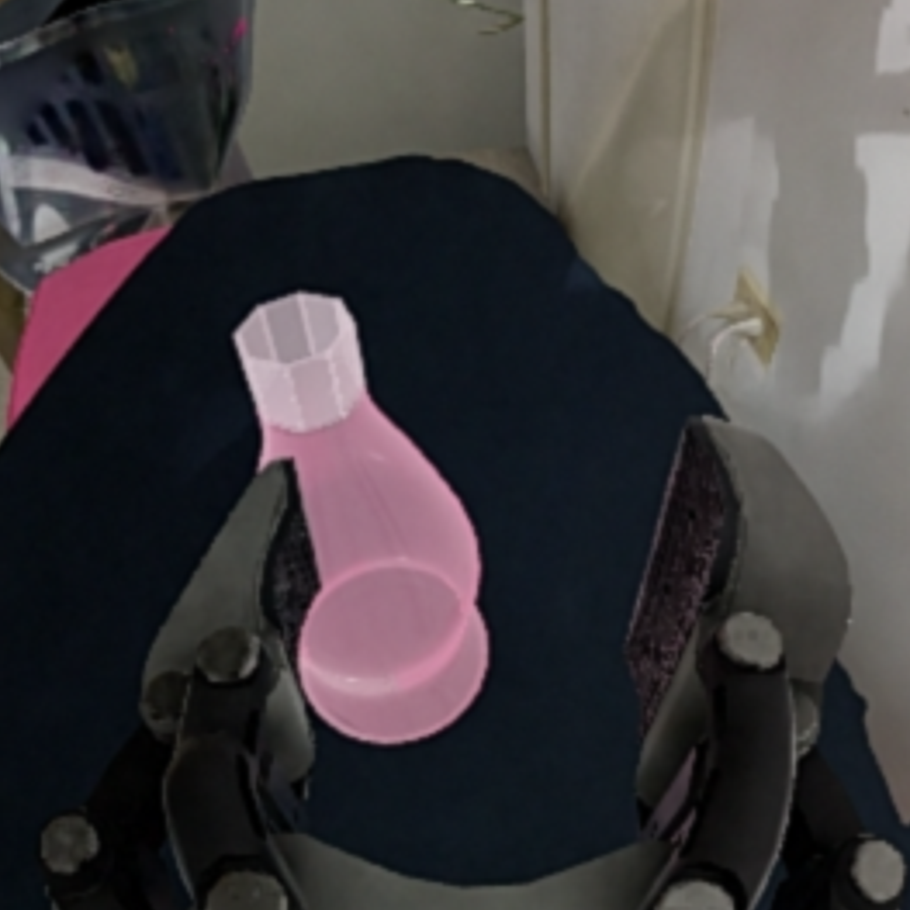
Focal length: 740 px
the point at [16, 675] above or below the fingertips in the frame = Below.
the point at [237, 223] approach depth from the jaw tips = 0.359 metres.
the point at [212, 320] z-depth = 0.400 metres.
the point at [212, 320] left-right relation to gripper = Left.
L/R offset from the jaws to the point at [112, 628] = Left: 0.142 metres.
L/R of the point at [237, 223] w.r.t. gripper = Left.
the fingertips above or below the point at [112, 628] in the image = Above.
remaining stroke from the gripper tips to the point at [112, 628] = 0.050 metres.
